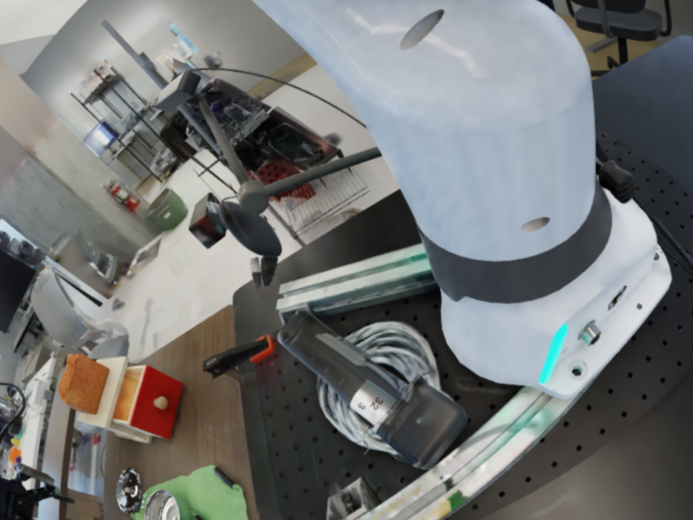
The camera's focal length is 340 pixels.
Input: Okay, the black cylinder at pixel 392,424 versus the wooden box at pixel 150,392: which one's closer to the camera?
Output: The black cylinder.
Input: Which is the more faraway one, the grey chair at pixel 69,325 or the steel pot lid at pixel 132,490?
Output: The grey chair.
Input: Which one's nearer, pixel 477,192 or pixel 399,245?
Output: Pixel 477,192.
Input: Between pixel 212,411 and pixel 369,153, which is nearer the lens?
Output: Pixel 369,153.
Input: How far back is pixel 204,317 relative to pixel 602,375, as seen by the camera in inches?
Output: 64.9 inches.
Input: Pixel 250,309 is how far from the camera in inches?
Output: 20.2 inches.
Input: Q: distance between the black cylinder at pixel 392,424 and the wooden box at pixel 150,392 in inches?
Output: 18.2 inches.
